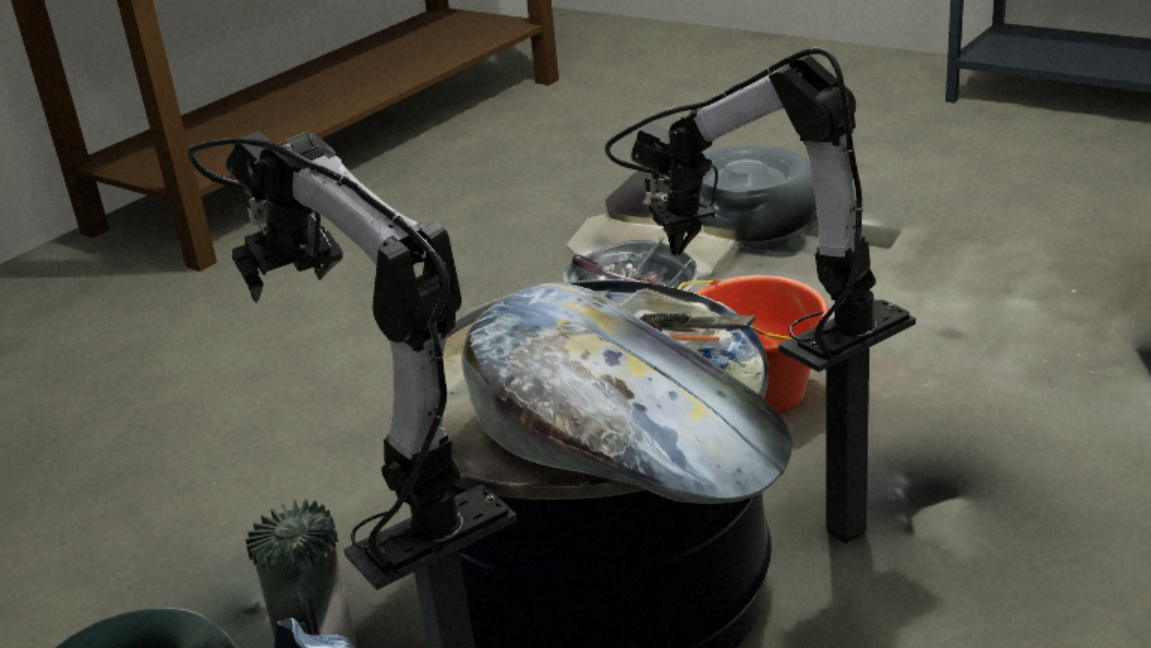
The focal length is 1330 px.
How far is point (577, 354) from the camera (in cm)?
196.3
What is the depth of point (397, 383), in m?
1.705
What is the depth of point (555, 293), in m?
2.114
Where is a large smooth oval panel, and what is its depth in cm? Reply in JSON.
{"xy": [568, 401], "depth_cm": 189.5}
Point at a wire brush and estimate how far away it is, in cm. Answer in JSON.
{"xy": [712, 321], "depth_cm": 219.2}
